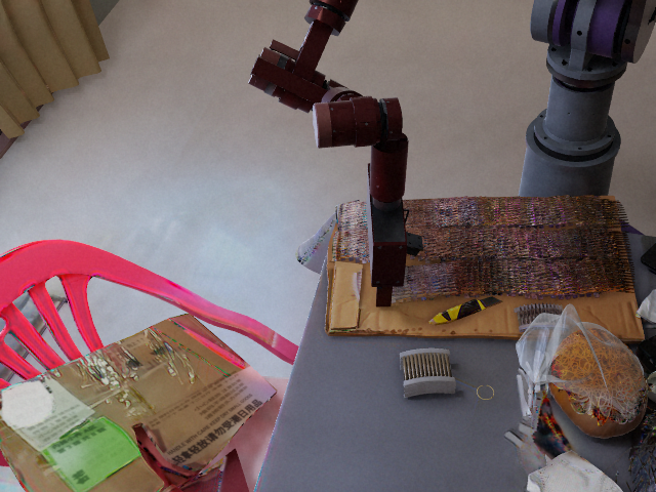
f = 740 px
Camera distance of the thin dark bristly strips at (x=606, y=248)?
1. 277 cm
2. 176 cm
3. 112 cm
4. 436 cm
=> 3.
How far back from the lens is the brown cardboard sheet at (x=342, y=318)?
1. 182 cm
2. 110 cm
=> 2.
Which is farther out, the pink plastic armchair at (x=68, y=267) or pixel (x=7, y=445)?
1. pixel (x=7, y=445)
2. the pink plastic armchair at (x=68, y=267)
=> 2.
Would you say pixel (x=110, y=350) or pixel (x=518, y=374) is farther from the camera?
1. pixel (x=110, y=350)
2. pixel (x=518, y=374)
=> 1.
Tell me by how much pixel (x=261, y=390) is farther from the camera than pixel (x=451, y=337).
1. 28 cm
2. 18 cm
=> 1.
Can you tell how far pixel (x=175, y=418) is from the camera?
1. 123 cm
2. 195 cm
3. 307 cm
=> 1.
